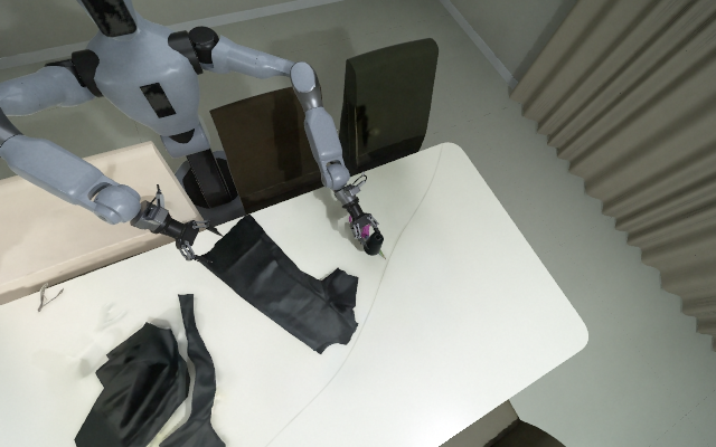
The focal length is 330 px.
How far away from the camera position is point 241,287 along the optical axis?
122.5cm

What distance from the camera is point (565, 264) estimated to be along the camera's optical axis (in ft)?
7.535

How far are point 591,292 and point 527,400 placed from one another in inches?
34.98

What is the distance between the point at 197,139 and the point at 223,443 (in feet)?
3.754

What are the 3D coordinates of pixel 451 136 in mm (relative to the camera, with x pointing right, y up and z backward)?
(752, 698, -2631)

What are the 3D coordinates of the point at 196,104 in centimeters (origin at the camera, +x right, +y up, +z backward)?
(-59.7, 44.0, -120.6)

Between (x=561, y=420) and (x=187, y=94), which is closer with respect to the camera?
(x=187, y=94)

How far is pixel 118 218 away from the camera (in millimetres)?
811

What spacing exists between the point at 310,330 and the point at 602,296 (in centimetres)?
211.8

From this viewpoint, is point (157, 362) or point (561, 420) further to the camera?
point (561, 420)

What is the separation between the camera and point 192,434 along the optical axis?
39.99 inches

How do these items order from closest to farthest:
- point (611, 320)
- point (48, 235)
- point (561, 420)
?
point (48, 235), point (561, 420), point (611, 320)

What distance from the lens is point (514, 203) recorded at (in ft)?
8.027

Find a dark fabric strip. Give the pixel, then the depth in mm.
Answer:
(206, 388), 1039 mm

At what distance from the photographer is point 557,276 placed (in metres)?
2.252

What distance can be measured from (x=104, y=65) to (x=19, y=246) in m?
0.780

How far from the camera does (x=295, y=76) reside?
1.092m

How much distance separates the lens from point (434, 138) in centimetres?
260.7
